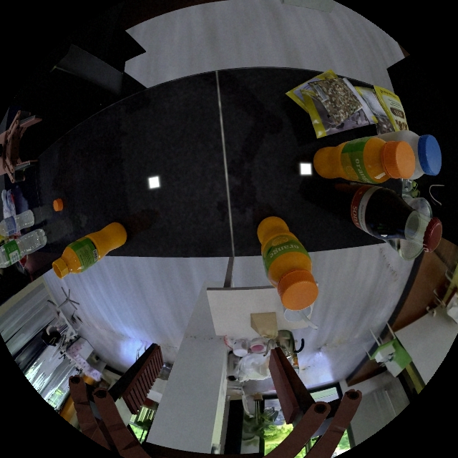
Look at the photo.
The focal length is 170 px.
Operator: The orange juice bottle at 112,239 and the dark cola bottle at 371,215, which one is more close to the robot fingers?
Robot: the dark cola bottle
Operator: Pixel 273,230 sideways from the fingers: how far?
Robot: right 63 millimeters
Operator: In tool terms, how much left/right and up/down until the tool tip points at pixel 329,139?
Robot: right 170 millimeters; up 243 millimeters
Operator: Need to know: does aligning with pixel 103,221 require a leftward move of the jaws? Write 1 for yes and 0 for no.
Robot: 1
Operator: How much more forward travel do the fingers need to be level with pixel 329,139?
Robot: 91 millimeters
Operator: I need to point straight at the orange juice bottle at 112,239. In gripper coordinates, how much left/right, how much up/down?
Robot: left 193 millimeters; up 85 millimeters
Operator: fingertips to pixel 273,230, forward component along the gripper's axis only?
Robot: 82 millimeters
